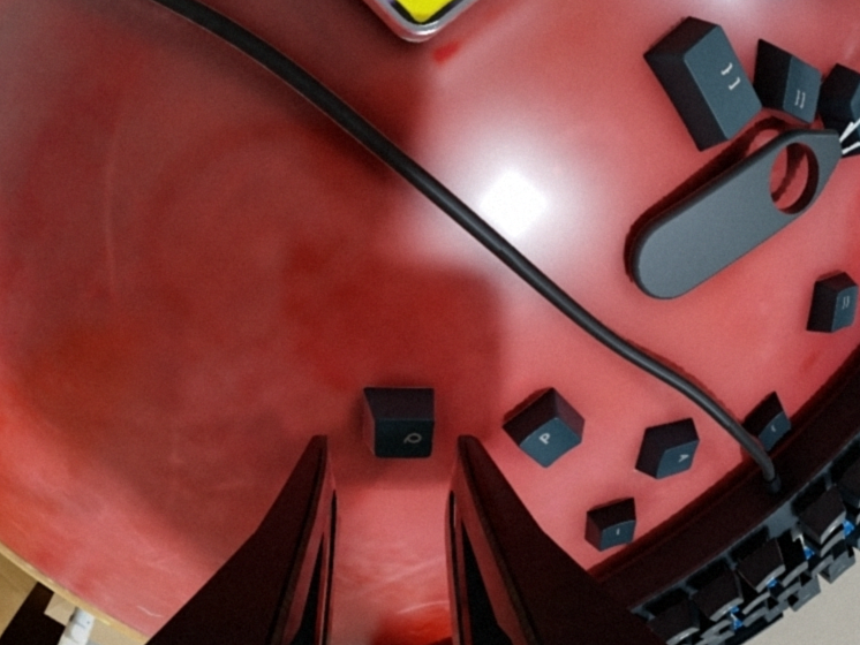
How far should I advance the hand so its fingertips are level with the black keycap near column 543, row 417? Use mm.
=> 12
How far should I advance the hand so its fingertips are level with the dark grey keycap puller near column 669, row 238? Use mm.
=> 21
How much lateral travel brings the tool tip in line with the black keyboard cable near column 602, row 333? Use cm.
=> right 5.2
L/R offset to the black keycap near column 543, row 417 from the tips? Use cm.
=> right 3.9
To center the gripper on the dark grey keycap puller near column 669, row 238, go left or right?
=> right
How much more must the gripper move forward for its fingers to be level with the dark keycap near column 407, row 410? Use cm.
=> 1.3
